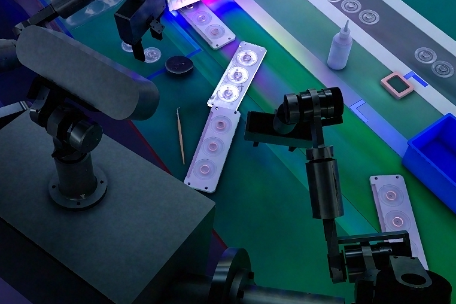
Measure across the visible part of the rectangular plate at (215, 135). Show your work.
Physical span ≈ 7.5 cm
Edges: (198, 143), (227, 153)
Span in the image = √((227 − 198)² + (153 − 143)²) = 31 px
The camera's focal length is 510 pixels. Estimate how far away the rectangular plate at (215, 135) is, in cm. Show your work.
Distance from the camera = focal length × physical span ÷ span in the image = 510 × 7.5 ÷ 31 = 123.4 cm
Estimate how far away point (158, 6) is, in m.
1.258
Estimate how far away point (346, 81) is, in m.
1.305
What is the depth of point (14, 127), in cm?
66.9
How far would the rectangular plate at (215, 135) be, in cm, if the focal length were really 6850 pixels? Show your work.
Distance from the camera = focal length × physical span ÷ span in the image = 6850 × 7.5 ÷ 31 = 1657.3 cm
